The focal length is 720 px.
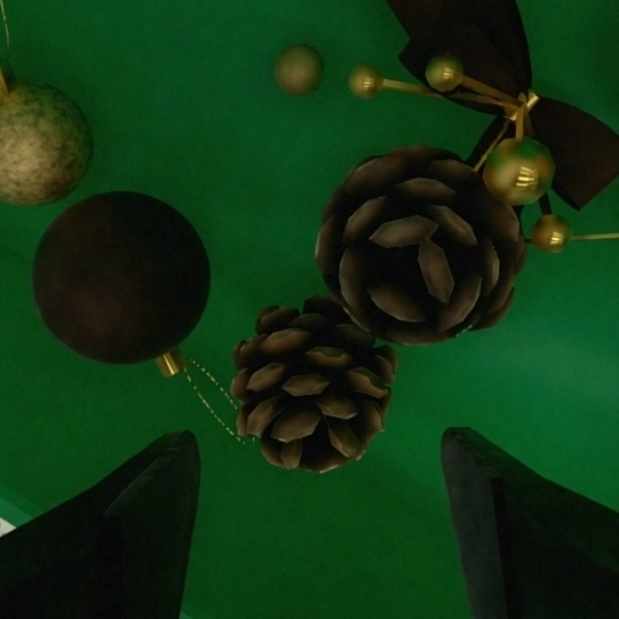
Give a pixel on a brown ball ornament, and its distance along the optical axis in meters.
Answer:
(89,288), 0.146 meters

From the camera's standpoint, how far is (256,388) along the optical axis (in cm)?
15.2

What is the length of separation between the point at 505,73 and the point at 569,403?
8.3cm

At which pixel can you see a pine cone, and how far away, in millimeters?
[293,385], 149 millimeters

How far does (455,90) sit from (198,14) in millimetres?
58

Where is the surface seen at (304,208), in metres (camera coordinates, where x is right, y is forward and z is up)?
(-0.001, 0.161, 0.023)

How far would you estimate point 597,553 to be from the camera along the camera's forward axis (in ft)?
0.255

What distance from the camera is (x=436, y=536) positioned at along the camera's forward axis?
0.652 feet

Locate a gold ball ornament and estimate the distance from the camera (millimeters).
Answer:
(28, 128), 147 millimeters

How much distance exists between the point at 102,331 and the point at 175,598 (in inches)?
2.15

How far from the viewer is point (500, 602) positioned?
0.355ft

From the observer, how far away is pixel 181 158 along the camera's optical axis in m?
0.165

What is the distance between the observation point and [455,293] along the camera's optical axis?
0.383 ft

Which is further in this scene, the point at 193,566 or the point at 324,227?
the point at 193,566

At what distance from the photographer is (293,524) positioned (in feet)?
0.602

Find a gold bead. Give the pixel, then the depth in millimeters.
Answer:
(304, 72), 133 millimeters

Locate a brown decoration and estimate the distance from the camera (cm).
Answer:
(442, 216), 11.6 cm

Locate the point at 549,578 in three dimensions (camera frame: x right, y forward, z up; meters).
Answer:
(0.029, 0.089, -0.033)

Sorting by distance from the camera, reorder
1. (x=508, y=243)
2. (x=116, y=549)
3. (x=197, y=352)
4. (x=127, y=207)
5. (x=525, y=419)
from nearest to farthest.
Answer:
(x=116, y=549) < (x=508, y=243) < (x=127, y=207) < (x=525, y=419) < (x=197, y=352)

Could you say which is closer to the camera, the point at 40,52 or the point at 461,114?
the point at 461,114

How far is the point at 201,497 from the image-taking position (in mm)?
178

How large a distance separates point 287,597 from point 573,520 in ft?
0.326
